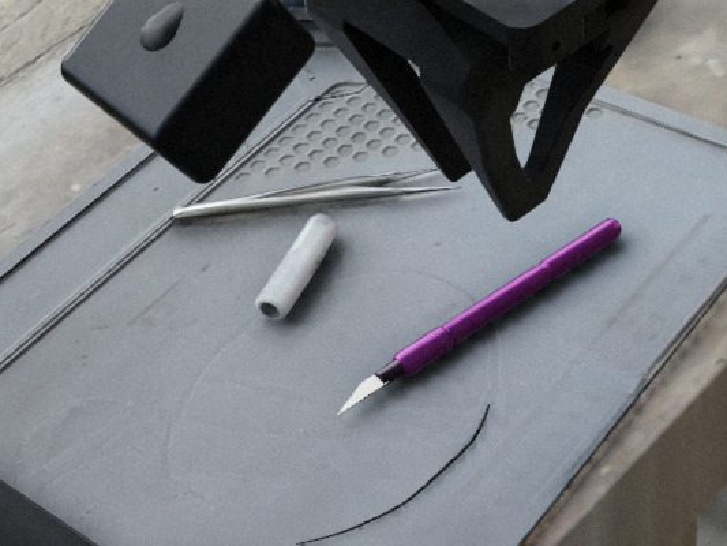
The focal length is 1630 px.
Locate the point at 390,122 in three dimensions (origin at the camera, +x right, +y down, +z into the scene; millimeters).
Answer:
(10, -57, 617)

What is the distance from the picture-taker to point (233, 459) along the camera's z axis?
511mm

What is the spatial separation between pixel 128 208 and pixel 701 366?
0.217 metres

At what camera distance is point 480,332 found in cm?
53.5

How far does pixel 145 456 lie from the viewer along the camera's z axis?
516 millimetres

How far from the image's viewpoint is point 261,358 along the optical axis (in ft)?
1.770

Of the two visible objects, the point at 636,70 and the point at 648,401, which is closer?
the point at 648,401

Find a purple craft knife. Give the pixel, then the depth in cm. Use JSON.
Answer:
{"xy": [509, 294], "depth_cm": 53.6}

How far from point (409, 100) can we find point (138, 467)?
152mm

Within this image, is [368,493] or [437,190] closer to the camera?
[368,493]

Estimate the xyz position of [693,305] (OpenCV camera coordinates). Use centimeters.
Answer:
(10.8, 1.0, 53.2)

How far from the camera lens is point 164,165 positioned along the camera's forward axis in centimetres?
61.5

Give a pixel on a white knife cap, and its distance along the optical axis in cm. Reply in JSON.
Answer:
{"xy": [280, 290], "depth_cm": 54.6}

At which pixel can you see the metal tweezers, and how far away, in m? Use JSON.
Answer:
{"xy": [345, 194], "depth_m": 0.586}

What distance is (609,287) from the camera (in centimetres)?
54.2

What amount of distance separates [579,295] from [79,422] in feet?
0.554

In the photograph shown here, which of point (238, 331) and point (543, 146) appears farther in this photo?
point (238, 331)

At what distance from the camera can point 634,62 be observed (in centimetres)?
62.8

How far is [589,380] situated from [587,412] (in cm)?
1.3

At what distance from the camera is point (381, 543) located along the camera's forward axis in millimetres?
481
